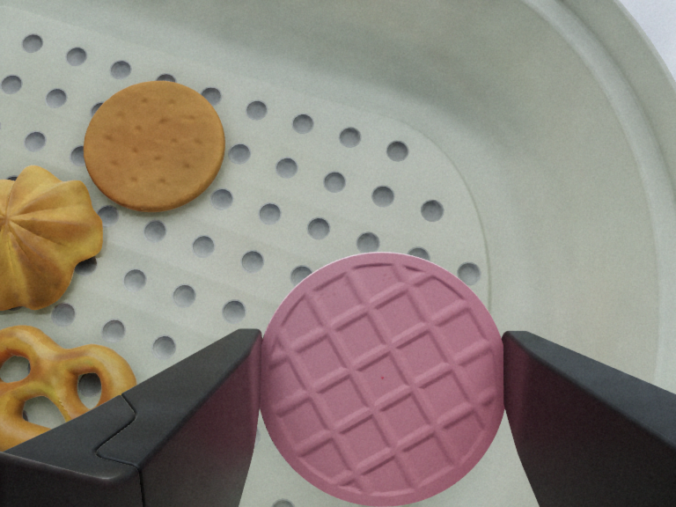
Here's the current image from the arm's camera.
The pink round cookie at (349, 366) and the flat round brown cookie at (170, 167) are 10 centimeters apart.
The Euclidean distance from the surface at (62, 77) to the surface at (242, 156) measures 7 centimeters.
The distance between the lens and the flat round brown cookie at (170, 167) is 18 centimeters.
